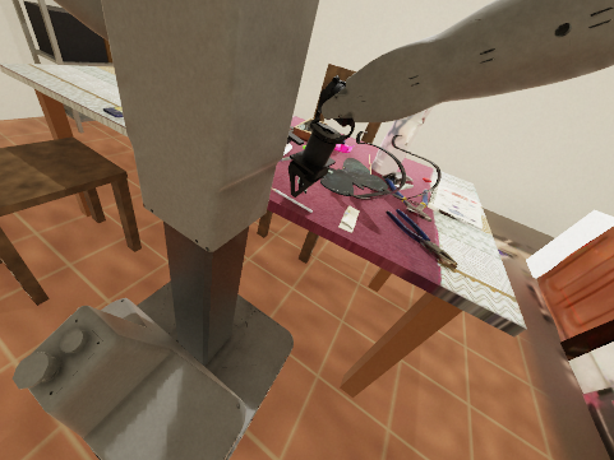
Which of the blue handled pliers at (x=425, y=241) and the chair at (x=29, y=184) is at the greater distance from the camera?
chair
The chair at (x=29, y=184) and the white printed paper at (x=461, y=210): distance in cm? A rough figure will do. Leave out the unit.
144
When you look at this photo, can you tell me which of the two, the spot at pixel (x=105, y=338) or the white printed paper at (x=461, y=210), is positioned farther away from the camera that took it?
white printed paper at (x=461, y=210)
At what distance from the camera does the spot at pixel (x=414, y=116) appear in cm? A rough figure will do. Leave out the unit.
77
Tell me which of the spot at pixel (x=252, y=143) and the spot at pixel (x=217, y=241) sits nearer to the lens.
spot at pixel (x=252, y=143)
